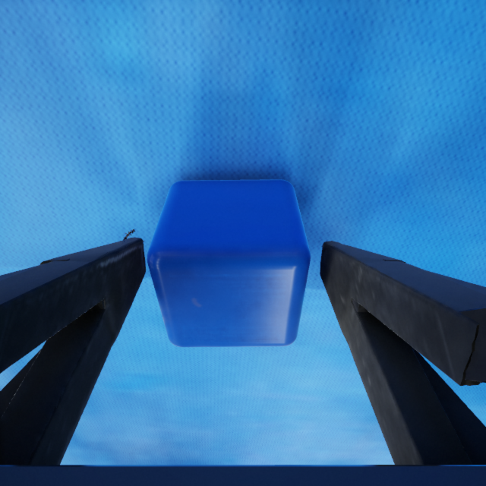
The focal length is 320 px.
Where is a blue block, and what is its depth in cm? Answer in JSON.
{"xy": [238, 244], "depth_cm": 7.7}
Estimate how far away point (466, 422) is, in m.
0.064
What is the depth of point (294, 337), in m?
0.096
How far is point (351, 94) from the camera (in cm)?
8.9
